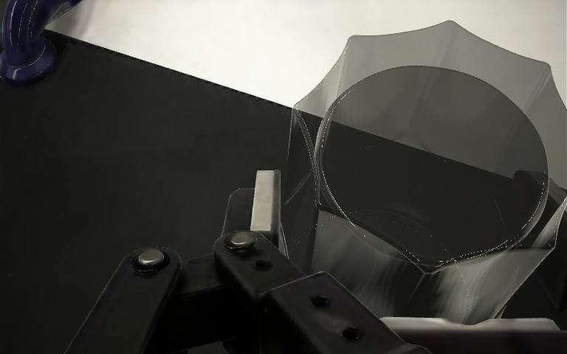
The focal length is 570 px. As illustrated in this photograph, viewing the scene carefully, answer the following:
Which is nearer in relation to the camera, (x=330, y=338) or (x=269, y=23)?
(x=330, y=338)

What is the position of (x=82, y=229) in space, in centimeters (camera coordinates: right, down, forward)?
(-8.7, 2.3, 24.6)

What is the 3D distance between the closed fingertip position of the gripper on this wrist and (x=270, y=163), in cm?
9.4

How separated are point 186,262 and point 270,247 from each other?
1.9 centimetres

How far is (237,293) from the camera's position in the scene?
0.358ft

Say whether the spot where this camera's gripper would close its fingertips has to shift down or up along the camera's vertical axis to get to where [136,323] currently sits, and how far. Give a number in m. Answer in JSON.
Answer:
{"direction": "down", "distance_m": 0.020}

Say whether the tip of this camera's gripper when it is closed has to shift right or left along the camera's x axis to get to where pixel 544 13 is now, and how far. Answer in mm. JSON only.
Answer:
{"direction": "right", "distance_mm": 102}

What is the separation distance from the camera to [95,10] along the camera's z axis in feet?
1.030

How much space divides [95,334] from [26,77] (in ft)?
0.748

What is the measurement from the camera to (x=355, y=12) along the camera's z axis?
30.1cm

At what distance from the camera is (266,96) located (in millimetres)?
278

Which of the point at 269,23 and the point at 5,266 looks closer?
the point at 5,266

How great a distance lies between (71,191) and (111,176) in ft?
0.061

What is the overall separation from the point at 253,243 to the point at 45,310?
5.93 inches

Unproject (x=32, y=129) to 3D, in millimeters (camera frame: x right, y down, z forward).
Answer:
(-122, -23, 274)

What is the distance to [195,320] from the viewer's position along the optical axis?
0.115 meters

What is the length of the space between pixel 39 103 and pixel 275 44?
122 mm

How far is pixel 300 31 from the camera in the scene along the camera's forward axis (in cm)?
29.7

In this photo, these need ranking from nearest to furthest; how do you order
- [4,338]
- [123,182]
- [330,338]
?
[330,338] < [4,338] < [123,182]

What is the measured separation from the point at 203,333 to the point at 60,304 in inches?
5.40

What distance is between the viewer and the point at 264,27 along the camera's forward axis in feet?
0.984

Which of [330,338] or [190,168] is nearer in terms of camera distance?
[330,338]

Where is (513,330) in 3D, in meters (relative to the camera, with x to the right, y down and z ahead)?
(0.039, 0.026, 0.096)

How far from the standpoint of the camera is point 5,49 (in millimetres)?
283

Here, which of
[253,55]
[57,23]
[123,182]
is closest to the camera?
[123,182]

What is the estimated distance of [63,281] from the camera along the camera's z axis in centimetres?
23.5

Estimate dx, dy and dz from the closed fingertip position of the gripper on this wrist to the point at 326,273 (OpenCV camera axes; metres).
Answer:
(-0.025, 0.012, -0.071)
